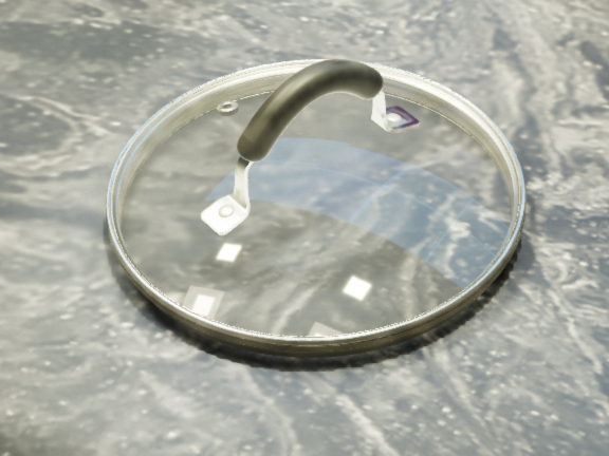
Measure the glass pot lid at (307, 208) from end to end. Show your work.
Real span: about 16.6 cm
Opposite edges: (105, 208), (525, 208)
Apparent span = 525 - 105 = 420 px
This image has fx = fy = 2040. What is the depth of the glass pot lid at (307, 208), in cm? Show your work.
Depth = focal length * real span / apparent span = 2040 * 16.6 / 420 = 80.6 cm
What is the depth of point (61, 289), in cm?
80.4
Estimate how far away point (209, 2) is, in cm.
93.4
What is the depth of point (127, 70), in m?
0.902
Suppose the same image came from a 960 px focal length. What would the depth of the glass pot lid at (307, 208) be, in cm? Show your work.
Depth = focal length * real span / apparent span = 960 * 16.6 / 420 = 37.9 cm
